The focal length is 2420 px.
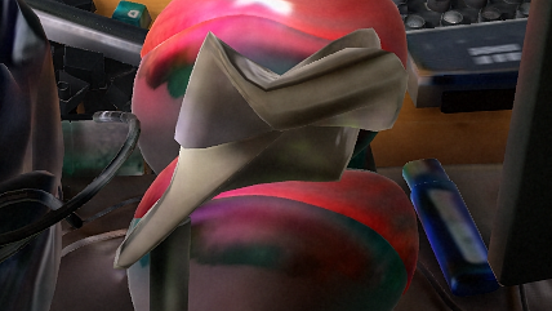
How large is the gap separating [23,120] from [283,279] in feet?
0.47

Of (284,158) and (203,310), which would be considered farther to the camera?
(203,310)

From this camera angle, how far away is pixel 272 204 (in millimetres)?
791

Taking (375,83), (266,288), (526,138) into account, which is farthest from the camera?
(526,138)

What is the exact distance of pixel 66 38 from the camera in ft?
3.60

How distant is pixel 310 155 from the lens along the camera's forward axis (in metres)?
0.71

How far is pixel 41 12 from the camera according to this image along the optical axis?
1.10 meters

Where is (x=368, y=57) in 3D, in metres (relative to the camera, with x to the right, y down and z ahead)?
(0.025, -0.026, 0.652)

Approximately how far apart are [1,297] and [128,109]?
267mm

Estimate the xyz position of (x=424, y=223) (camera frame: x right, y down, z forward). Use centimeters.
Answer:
(6.3, 2.9, 102.1)

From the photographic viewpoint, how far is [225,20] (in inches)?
34.45

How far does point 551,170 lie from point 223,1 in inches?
5.29

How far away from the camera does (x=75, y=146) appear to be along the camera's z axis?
3.402ft

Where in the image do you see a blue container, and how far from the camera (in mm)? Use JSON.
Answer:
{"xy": [466, 280], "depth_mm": 990}

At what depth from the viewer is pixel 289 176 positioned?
2.389 ft

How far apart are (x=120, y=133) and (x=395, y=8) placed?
184mm

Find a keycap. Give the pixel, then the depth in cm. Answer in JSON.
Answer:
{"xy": [85, 70], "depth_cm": 108.0}

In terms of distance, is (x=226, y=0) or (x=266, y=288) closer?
(x=266, y=288)

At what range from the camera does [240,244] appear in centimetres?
78.9
